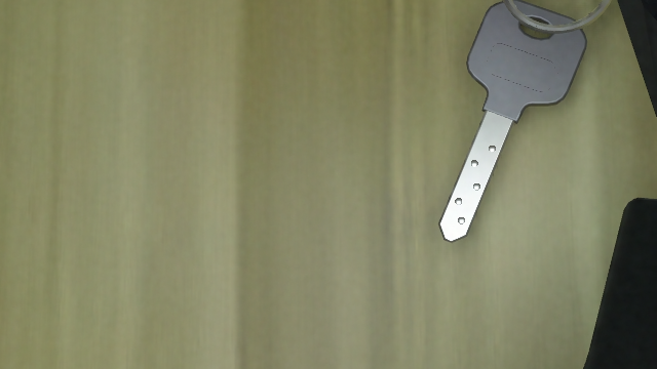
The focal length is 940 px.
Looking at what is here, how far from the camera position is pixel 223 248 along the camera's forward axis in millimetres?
241

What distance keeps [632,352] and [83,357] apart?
19.1cm

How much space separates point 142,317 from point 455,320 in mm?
80

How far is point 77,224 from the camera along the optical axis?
0.249 m

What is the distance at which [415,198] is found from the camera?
23.3 centimetres

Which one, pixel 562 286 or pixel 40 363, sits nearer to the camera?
pixel 562 286

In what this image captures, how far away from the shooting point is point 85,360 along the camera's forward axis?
24.4 cm

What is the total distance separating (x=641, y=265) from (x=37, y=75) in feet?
0.662

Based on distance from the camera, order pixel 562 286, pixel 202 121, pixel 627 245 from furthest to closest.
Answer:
pixel 202 121
pixel 562 286
pixel 627 245

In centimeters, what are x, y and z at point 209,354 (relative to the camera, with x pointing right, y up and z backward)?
(-3.0, -4.3, -23.8)

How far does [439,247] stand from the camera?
23.1 cm

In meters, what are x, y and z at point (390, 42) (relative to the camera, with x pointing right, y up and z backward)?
(0.016, 0.036, -0.239)

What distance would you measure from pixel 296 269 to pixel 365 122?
4.1cm

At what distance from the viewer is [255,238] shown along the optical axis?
23.9cm

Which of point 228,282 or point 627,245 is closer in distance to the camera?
point 627,245

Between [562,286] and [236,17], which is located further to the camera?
[236,17]

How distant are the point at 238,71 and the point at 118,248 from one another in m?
0.056

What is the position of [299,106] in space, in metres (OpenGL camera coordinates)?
(-0.008, 0.020, -0.241)

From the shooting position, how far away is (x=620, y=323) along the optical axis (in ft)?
0.268

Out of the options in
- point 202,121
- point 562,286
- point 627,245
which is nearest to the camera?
point 627,245

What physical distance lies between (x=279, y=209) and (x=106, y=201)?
4.7 cm

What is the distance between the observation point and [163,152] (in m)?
0.247

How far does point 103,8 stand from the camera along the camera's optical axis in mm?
254
